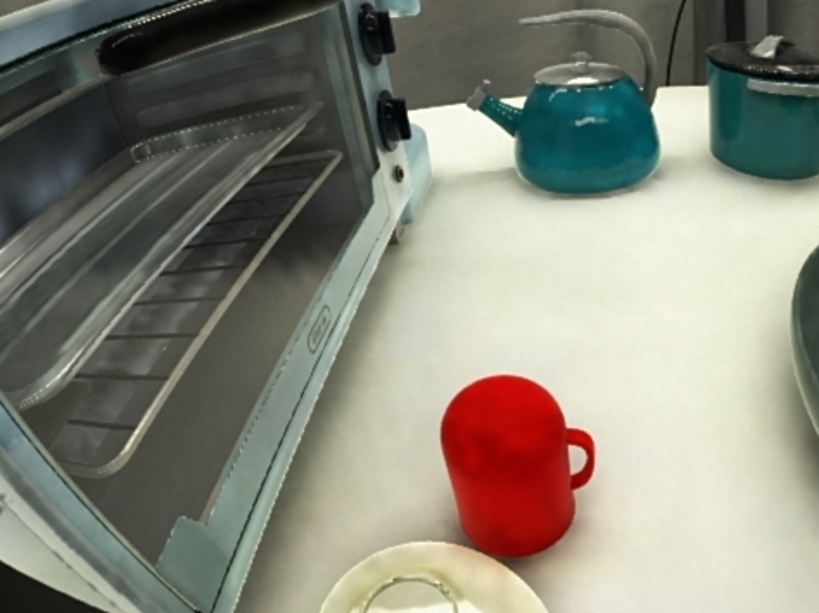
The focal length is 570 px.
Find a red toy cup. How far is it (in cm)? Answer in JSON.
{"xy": [482, 439], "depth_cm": 16.2}
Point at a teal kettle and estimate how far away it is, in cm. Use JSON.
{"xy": [612, 116], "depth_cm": 38.3}
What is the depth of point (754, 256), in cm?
31.7
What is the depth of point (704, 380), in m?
0.244
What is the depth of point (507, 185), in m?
0.439
